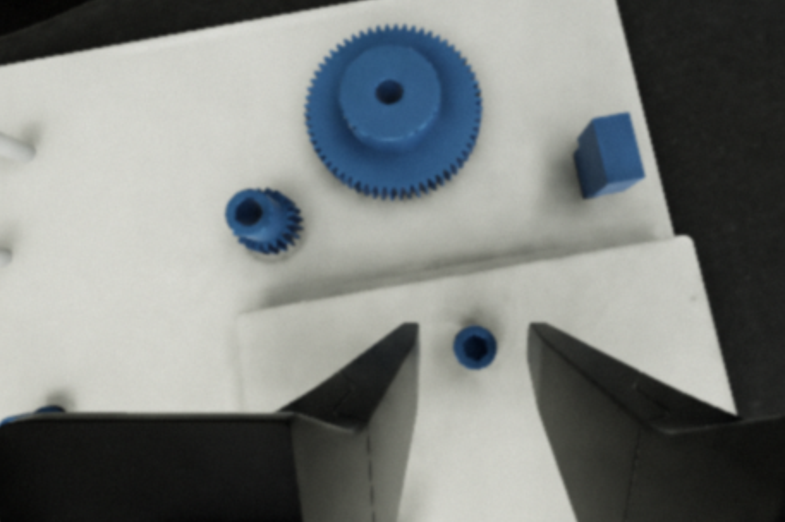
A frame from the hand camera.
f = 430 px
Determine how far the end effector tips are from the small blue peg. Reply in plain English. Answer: That's about 0.015 m.
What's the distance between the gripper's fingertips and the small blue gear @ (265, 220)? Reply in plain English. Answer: Looks like 0.075 m.
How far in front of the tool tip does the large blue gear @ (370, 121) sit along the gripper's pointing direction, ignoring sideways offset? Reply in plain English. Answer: The large blue gear @ (370, 121) is 0.045 m ahead.
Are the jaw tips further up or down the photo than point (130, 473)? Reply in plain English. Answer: The jaw tips are further up in the photo.
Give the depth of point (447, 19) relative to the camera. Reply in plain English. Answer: Somewhere near 0.163 m.
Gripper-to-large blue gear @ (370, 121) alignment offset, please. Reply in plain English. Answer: About 0.032 m to the left and 0.055 m up.
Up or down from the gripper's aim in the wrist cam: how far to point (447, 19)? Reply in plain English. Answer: Approximately 0.092 m up.
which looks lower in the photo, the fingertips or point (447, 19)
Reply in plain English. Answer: In the photo, the fingertips appear lower than point (447, 19).
